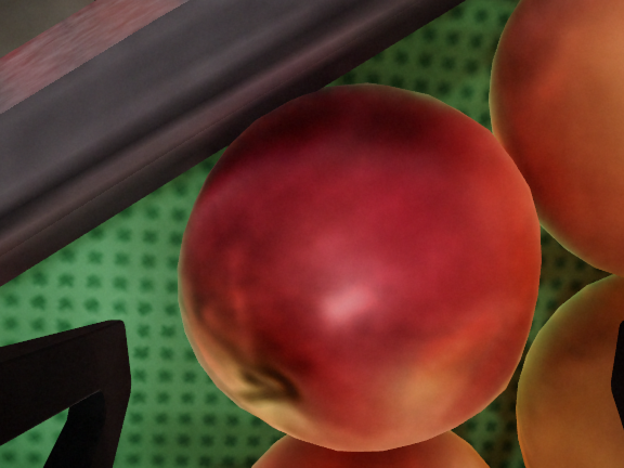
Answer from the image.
> Which one is less deep in the scene, the surface at (x=416, y=450) or the red apple at (x=417, y=236)?
red apple at (x=417, y=236)
> Is distance camera to the surface at (x=359, y=440) smaller than 30 cm?
yes
> Judging by depth only, is the surface at (x=91, y=423) nearer to the viewer than the surface at (x=429, y=442)?
yes
> Please give distance of the surface at (x=359, y=440) from the red apple at (x=417, y=236). [cm]
4.6
